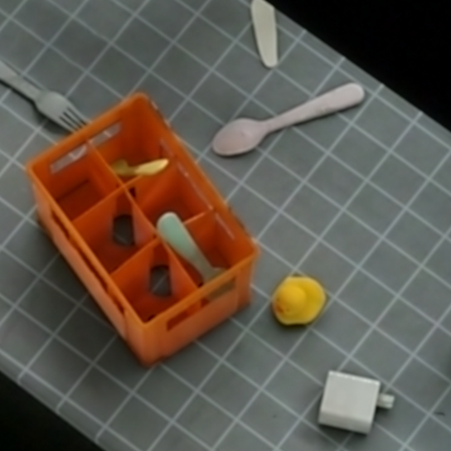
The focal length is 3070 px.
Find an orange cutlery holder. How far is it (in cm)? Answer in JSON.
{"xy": [69, 200], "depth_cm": 297.6}
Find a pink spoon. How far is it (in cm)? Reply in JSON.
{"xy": [248, 135], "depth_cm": 299.4}
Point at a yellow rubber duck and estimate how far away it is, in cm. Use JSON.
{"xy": [289, 306], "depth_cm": 291.8}
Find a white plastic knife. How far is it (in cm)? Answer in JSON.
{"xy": [268, 40], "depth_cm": 303.0}
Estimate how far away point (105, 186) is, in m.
2.929
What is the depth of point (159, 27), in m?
3.034
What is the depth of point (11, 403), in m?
3.741
